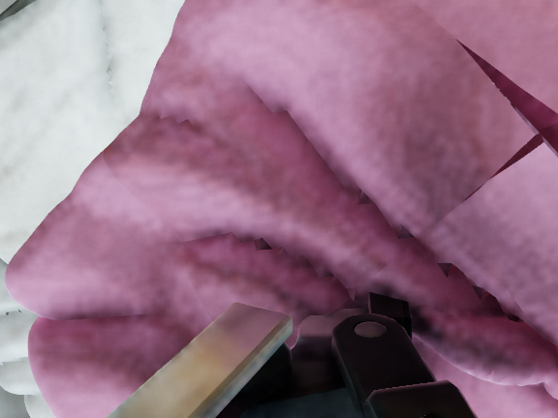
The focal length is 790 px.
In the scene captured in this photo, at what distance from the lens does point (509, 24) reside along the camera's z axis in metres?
0.126

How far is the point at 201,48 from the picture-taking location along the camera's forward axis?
0.514 ft

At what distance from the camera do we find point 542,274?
120 millimetres

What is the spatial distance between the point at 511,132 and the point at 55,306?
0.111m

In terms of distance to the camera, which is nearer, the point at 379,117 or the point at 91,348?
the point at 379,117

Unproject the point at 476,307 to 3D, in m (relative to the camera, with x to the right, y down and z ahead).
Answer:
(0.034, 0.017, 0.137)

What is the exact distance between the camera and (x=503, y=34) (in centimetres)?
12.6

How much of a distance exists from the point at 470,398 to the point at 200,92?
77 mm

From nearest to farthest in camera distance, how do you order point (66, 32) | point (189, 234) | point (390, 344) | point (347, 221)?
point (390, 344), point (347, 221), point (189, 234), point (66, 32)

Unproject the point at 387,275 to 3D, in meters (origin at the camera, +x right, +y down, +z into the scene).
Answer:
(0.019, 0.011, 0.135)

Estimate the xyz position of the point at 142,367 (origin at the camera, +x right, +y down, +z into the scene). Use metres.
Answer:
(-0.027, 0.031, 0.156)

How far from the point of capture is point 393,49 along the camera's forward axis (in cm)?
12.9

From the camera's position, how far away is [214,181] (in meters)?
0.152

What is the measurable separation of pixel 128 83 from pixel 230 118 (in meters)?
0.218

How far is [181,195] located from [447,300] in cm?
5.5

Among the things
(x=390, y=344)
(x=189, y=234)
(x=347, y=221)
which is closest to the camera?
(x=390, y=344)

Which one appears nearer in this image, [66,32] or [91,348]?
[91,348]

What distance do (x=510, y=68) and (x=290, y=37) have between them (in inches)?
1.55

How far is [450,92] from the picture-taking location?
12.4 centimetres

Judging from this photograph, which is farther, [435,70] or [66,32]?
[66,32]

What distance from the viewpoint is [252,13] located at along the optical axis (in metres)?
0.144

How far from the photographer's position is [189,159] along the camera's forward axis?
0.154 metres
